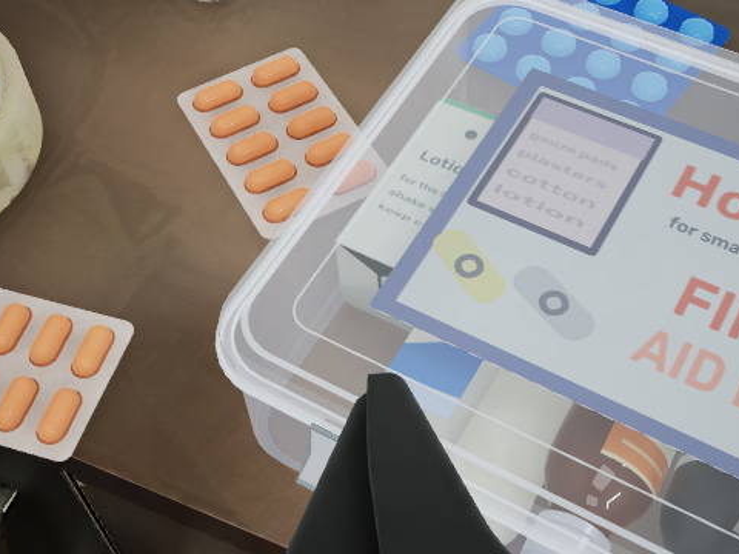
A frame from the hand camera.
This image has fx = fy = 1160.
Check which of the spot at pixel (x=328, y=553) and the spot at pixel (x=287, y=194) is farther from the camera. the spot at pixel (x=287, y=194)
I'd like to know the distance between the spot at pixel (x=287, y=194) and the spot at pixel (x=0, y=190). 9.1 centimetres
What's the depth of the spot at pixel (x=0, y=190) in this frame? 36.7 centimetres
More than 20 centimetres between the camera and the spot at pixel (x=68, y=493)? Answer yes or no. yes
How far apart, point to point, are the spot at pixel (x=253, y=180) and the spot at pixel (x=328, y=553)? 29.5 centimetres
What depth does the camera see the spot at pixel (x=253, y=180) at? 36.9 centimetres
Depth estimate for the spot at pixel (x=297, y=553), please. 8.1 centimetres
